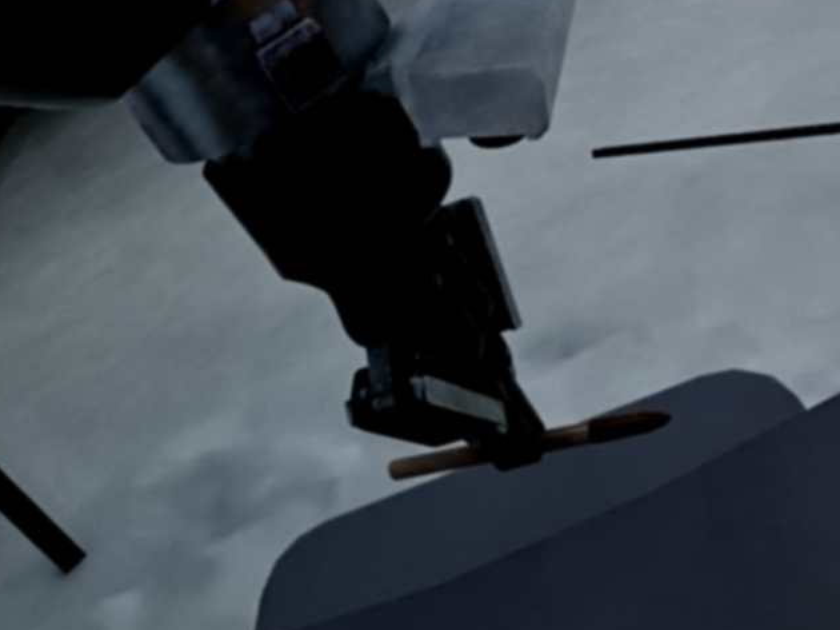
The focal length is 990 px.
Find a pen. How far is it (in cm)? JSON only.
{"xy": [620, 430], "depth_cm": 40.9}
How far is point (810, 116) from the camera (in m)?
1.927
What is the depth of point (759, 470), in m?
0.153
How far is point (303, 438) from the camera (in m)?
1.753
